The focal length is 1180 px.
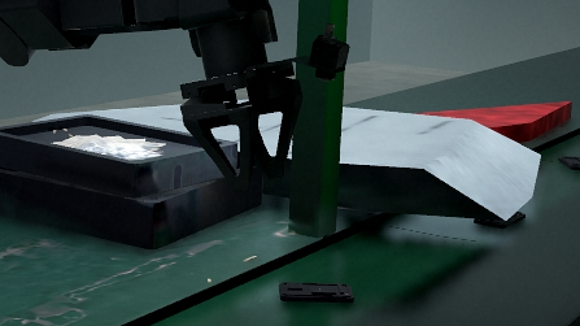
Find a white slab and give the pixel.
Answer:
(432, 156)

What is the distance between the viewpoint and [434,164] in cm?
132.9

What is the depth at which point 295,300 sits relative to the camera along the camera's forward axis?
3.570 feet

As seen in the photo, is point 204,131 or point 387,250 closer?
point 204,131

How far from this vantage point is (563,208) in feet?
4.906

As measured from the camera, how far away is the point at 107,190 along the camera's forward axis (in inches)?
47.79

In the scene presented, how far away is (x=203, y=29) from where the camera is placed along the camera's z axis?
1.019 m

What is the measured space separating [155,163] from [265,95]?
0.232m

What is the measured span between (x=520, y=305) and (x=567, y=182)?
0.570 m

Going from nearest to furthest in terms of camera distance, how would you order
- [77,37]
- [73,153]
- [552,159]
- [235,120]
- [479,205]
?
[235,120] → [77,37] → [73,153] → [479,205] → [552,159]

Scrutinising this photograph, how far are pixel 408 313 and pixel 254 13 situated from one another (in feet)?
0.999

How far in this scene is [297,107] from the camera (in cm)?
107.1

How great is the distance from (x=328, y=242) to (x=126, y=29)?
34.9 cm

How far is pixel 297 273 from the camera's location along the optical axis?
117.8cm

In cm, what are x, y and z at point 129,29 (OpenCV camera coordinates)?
(-14.6, -12.2, 107.0)

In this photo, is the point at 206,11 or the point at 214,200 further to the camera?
the point at 214,200

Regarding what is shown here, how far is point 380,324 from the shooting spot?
3.424 ft

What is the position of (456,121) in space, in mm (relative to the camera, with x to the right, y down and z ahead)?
(225, -56, 1603)
